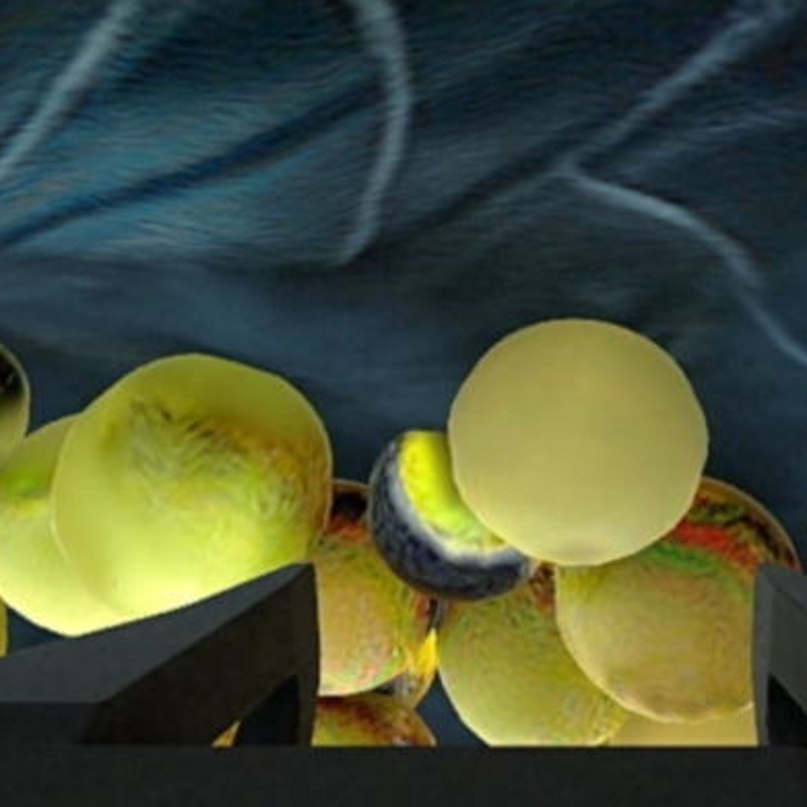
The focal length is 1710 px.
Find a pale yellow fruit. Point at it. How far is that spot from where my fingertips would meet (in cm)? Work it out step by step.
Where the fingertips would meet: at (535, 614), depth ≈ 19.4 cm
Pale yellow fruit: at (630, 432), depth ≈ 19.8 cm
Forward = object depth − fingertip depth = 19.8 − 19.4 = 0.4 cm
Right of the fingertips ≈ 1.1 cm
Down from the fingertips ≈ -2.0 cm
Straight-line distance = √(forward² + right² + down²) = √(0.4² + 1.1² + (-2.0)²) = 2.3 cm
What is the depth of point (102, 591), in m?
0.225
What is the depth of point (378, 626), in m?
0.251
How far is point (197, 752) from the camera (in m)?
0.112
